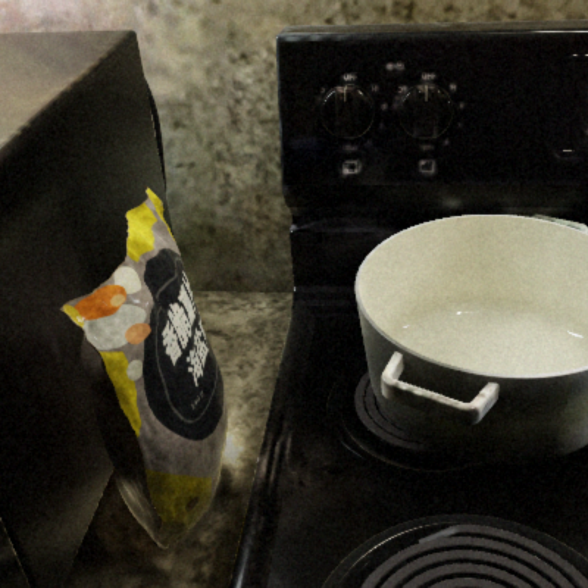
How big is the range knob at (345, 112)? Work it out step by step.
Real span ≈ 5.1 cm
Edges: (328, 130), (367, 92)
Span in pixels = √((367 − 328)² + (130 − 92)²) = 54 px
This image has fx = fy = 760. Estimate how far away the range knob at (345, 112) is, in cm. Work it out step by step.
Distance from the camera = focal length × real span / span in pixels = 760 × 5.1 / 54 = 71.8 cm
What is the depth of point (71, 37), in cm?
73.7
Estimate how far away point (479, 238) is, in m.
0.75
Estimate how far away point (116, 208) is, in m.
0.71
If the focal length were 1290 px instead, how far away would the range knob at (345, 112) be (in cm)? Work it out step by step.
Distance from the camera = focal length × real span / span in pixels = 1290 × 5.1 / 54 = 121.8 cm
